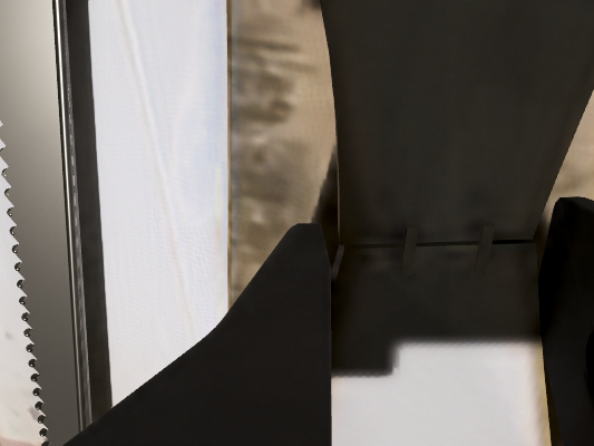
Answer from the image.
(1) Need depth of the point at 54,258 from the camera.
Solution: 17.1 centimetres.
(2) How far into the scene is the point at 198,19, counting from the camera?
Solution: 15.0 centimetres.
(3) Camera-to-hand saw at pixel 18,46 range?
Solution: 14.5 centimetres.
(4) How far does the point at 348,416 sit from the hand saw at pixel 18,46?
Solution: 9.4 centimetres.
(5) Compared with the point at 339,35, is the point at 324,125 closer to the camera? Yes or no?
Solution: No.
(6) What's the distance to the point at 157,386 from the camera position?
Solution: 4.2 centimetres.
